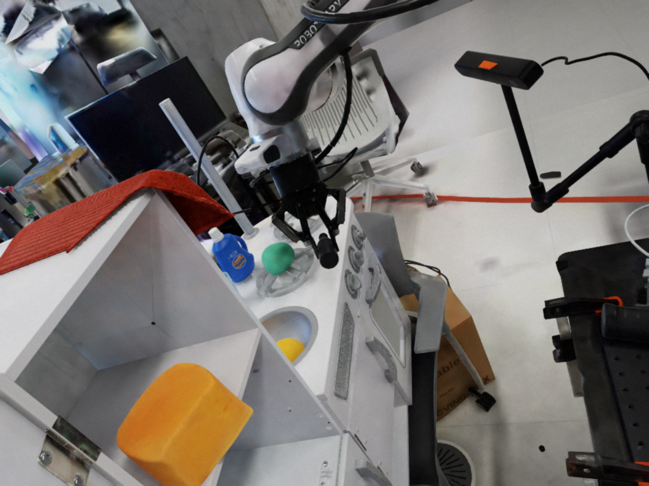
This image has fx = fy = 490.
Depth estimate for the red cloth at pixel 35,236, please. Answer in cm. Tell me briefly. Maybe 52.9 cm.
is the orange block at pixel 201,421 behind the spot at pixel 633,465 depth-wise
(yes/no) no
Give the 3D distance separating the red cloth at pixel 35,236 and the cabinet door at pixel 379,400. Answer in cm. Tell me briefly. Best guess: 62.8 cm.
What's the spatial distance between the blue detergent bottle at pixel 242,265 and the spot at pixel 542,155, in cm? Tell me briefly. 197.2 cm
Please report the distance between the lens and the blue detergent bottle at pixel 242,265. Answer in cm. Tell me briefly. That's 102.4 cm.
what's the real distance the orange block at pixel 201,421 to the green ball at pixel 277,260
Answer in cm. Tell me briefly. ~48.8 cm
